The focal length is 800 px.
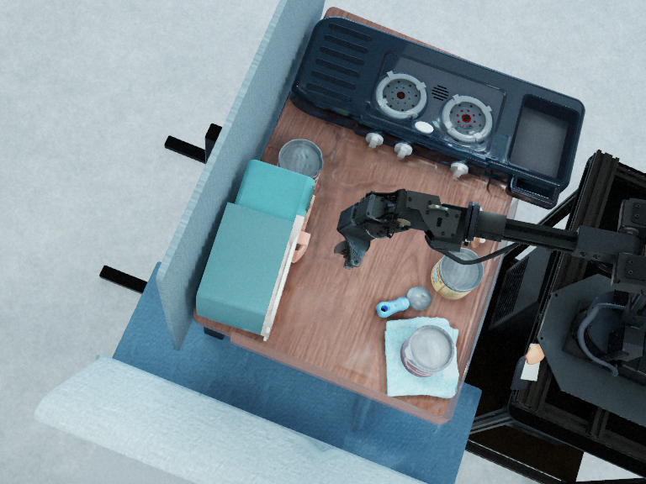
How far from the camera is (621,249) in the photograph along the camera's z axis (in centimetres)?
88.3

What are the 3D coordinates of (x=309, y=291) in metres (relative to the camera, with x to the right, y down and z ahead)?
(-0.021, 0.073, 1.192)

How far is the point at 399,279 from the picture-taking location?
1216 millimetres

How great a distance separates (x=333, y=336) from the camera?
117.5 cm

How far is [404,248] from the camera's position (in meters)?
1.233

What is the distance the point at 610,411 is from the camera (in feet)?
3.929

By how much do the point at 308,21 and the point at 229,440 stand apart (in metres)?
0.675

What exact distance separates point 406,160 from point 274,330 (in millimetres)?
351

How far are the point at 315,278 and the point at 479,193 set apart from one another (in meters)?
0.304

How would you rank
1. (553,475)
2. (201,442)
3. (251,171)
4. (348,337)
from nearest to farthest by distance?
(201,442) → (251,171) → (348,337) → (553,475)

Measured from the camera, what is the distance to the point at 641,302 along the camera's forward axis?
1.014 meters

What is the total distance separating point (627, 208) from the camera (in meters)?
0.890

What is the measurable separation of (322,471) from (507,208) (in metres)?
0.520

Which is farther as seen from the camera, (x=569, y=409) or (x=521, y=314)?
(x=521, y=314)

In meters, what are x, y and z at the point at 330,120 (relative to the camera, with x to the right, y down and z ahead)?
(0.013, -0.194, 1.275)

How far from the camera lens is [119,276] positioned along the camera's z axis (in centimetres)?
188.5

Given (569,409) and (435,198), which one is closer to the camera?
(435,198)
